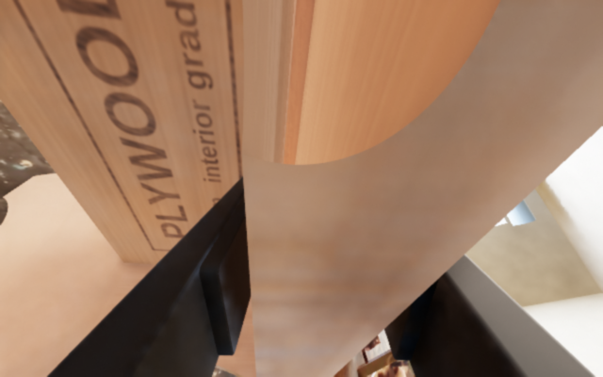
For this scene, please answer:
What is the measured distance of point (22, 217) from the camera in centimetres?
41.9

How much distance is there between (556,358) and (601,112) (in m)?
0.024

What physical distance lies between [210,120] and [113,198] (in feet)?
0.595

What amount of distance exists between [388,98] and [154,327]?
0.058m

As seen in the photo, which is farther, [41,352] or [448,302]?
[41,352]

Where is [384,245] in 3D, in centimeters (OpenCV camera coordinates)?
(1.0, 0.7, 2.5)

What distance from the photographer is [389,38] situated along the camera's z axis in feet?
0.175

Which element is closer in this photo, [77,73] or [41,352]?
[77,73]

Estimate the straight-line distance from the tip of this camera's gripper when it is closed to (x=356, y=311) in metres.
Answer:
0.041

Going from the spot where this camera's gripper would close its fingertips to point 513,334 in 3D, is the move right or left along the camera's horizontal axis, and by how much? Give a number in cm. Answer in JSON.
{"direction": "right", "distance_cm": 2.0}

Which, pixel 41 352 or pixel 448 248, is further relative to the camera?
pixel 41 352

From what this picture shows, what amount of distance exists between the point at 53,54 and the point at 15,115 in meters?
0.087

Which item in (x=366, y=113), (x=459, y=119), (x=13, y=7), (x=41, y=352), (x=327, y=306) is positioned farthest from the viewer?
(x=41, y=352)

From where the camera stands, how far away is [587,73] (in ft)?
0.045

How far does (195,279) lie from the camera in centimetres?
3.4

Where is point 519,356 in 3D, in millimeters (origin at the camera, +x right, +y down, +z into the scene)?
(22, 17, 23)

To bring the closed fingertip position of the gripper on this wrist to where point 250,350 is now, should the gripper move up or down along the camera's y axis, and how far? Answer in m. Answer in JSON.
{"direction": "down", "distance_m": 0.217}

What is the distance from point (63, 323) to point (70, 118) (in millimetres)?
290

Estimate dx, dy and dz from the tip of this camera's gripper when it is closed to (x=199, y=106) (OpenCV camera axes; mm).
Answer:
(-98, -83, 128)

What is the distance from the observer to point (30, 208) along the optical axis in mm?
435

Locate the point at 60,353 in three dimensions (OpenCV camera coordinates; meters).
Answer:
(-0.305, 0.210, 0.281)

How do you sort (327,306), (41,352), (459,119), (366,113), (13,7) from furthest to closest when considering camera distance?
(41,352) → (13,7) → (366,113) → (327,306) → (459,119)

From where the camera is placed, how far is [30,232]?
0.398 metres

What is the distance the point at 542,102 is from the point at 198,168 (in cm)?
27.0

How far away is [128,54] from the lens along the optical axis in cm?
17.6

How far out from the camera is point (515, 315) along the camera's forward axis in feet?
0.088

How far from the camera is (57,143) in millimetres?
228
